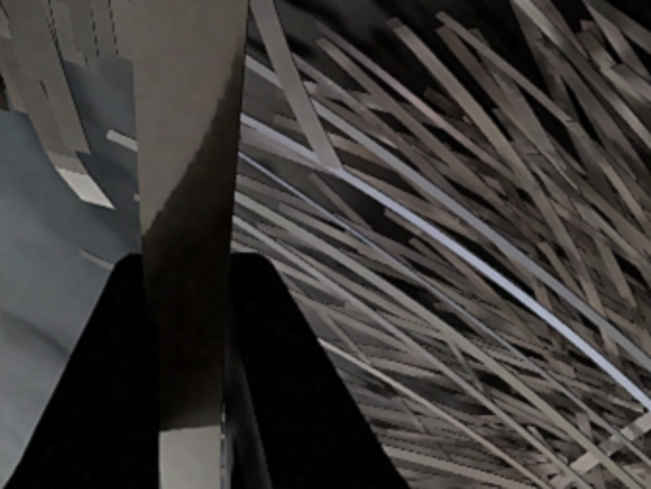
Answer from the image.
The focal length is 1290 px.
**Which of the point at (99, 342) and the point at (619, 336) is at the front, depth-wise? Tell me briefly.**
It looks like the point at (99, 342) is nearer.

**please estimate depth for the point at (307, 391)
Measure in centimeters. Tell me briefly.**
About 8.4cm.

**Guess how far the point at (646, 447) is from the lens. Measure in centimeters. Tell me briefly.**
Estimated at 83.7cm.

